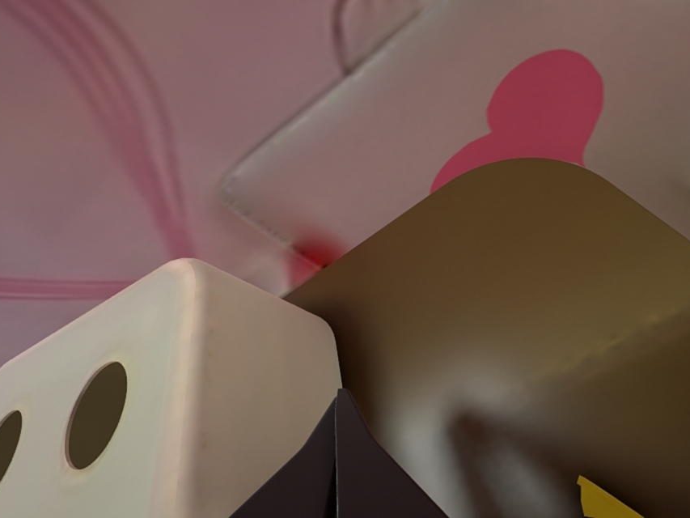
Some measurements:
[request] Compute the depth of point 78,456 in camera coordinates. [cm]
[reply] 20.9 centimetres
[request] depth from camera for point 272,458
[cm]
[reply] 11.6 centimetres
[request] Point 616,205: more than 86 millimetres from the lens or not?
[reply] yes
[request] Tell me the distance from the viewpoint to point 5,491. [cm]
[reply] 12.8 centimetres
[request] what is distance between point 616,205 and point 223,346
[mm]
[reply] 160 millimetres
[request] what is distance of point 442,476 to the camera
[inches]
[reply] 5.2 inches
